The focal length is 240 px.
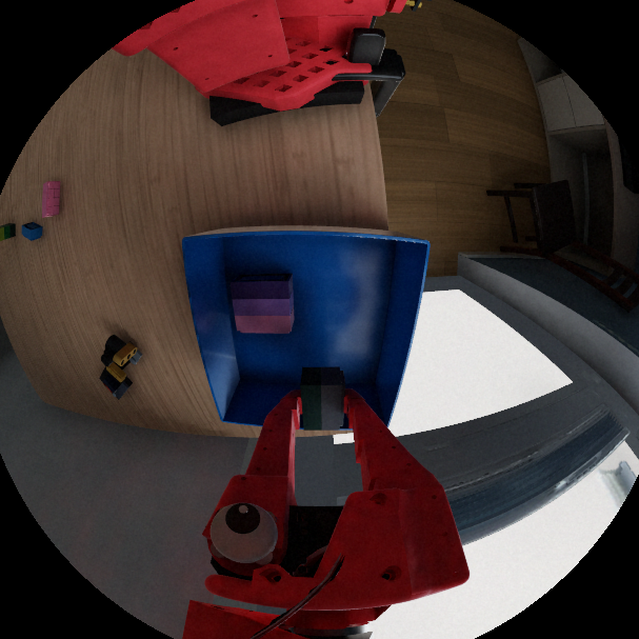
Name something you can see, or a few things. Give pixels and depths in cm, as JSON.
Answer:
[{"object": "chair", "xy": [548, 198], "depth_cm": 44.4}]

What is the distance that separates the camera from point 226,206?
0.12 m

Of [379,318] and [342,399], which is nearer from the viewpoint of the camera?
[342,399]

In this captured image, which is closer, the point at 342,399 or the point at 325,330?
the point at 342,399

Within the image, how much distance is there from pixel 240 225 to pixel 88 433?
343 millimetres

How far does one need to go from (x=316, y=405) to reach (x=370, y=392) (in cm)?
6.0

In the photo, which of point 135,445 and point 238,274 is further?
point 135,445

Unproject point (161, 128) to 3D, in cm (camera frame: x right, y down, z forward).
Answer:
(-10.0, -12.0, 9.4)

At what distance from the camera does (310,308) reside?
14.3 cm

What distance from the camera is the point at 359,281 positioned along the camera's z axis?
0.14 meters

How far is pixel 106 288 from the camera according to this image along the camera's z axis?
5.46 inches

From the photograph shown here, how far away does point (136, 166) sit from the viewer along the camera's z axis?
0.10 metres

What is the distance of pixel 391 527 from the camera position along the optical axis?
38mm

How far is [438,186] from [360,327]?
869 mm

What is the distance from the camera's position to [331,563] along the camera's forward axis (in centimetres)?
3.1

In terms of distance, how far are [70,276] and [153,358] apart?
0.395 feet

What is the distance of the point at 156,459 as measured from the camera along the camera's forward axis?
0.565 ft

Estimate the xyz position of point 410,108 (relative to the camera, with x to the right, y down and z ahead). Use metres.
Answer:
(0.325, -0.776, 0.597)
